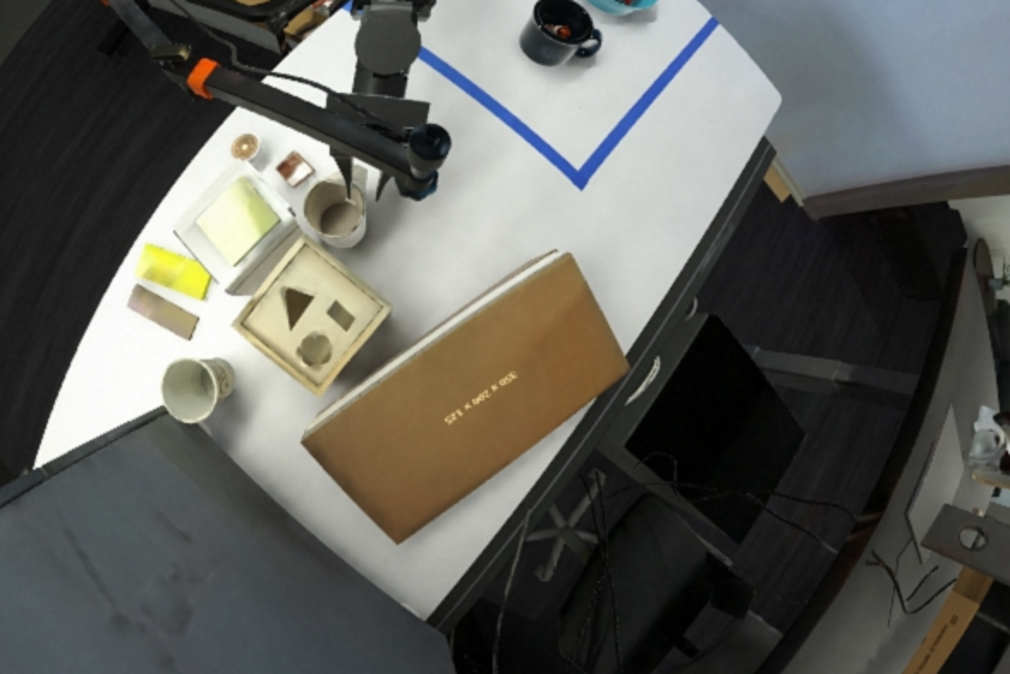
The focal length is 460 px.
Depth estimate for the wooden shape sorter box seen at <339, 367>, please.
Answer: It's 51.2 cm away.
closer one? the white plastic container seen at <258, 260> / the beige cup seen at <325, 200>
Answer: The white plastic container, I think.
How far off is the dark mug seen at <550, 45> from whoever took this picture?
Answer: I'd estimate 57.7 cm.
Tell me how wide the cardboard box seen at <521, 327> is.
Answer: Approximately 20.1 cm.
